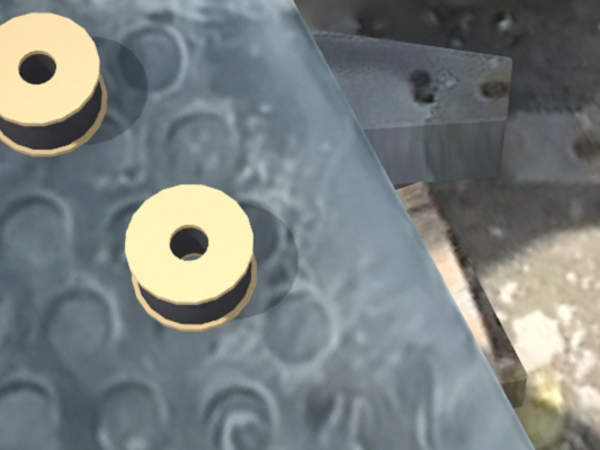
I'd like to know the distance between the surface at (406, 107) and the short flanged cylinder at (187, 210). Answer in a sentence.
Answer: The distance of the surface at (406, 107) from the short flanged cylinder at (187, 210) is about 1.0 m.
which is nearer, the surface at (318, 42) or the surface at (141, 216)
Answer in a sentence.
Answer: Measured from the camera, the closer of the surface at (318, 42) and the surface at (141, 216) is the surface at (141, 216).
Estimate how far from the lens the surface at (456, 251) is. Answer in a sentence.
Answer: The surface at (456, 251) has a depth from the camera of 1.5 m.
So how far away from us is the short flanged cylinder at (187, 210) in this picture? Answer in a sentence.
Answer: From the lens, the short flanged cylinder at (187, 210) is about 0.5 m away.
